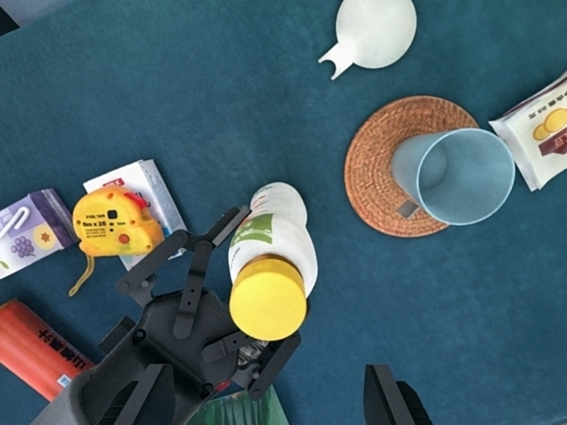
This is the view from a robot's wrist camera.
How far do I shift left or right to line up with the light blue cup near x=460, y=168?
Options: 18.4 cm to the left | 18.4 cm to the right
18.4 cm to the right
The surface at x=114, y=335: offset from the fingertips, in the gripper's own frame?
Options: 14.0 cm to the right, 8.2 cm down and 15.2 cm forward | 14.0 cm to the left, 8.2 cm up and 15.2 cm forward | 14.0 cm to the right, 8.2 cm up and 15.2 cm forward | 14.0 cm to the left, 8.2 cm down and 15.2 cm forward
14.0 cm to the left, 8.2 cm down and 15.2 cm forward
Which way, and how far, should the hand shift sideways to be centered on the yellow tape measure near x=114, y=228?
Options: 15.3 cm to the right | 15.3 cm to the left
15.3 cm to the left
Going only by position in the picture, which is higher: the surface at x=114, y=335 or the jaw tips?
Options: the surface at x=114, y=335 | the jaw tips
the surface at x=114, y=335
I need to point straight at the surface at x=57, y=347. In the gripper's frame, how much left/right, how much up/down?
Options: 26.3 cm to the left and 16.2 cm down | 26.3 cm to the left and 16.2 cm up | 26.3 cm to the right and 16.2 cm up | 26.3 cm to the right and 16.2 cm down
26.3 cm to the left and 16.2 cm down
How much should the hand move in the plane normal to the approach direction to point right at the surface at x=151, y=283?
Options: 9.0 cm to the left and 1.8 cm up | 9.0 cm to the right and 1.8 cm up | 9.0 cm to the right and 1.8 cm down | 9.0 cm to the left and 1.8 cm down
9.0 cm to the left and 1.8 cm down
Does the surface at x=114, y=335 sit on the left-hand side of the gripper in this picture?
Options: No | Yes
Yes
